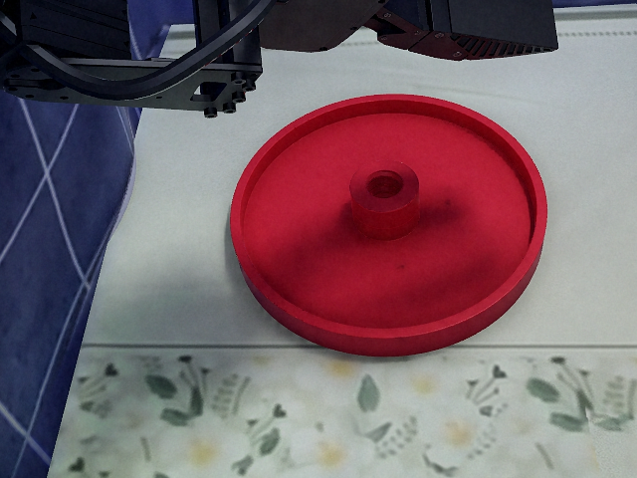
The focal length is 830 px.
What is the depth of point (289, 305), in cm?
47.9
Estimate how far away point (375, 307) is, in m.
0.488
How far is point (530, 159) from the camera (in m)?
0.527
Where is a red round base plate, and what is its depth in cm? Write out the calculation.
Location: (458, 222)
Edges: (230, 225), (546, 225)
Span in the image = 546 - 230 = 316 px
Physical span ≈ 19.3 cm
Depth = focal length × physical span / span in the image = 830 × 19.3 / 316 = 50.7 cm
